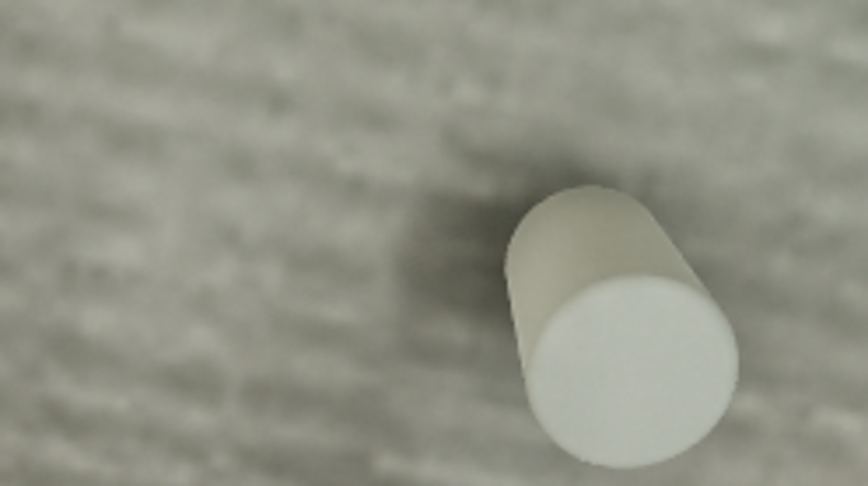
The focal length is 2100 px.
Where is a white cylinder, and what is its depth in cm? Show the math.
Pixel: (586, 344)
Endpoints: (525, 390), (690, 269)
Apparent span = sqrt((690 - 525)^2 + (390 - 269)^2) = 205 px
Actual span ≈ 1.8 cm
Distance = focal length * actual span / apparent span = 2100 * 1.8 / 205 = 18.4 cm
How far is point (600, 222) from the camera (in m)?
0.200
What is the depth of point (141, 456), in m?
0.226
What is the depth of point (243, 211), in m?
0.214
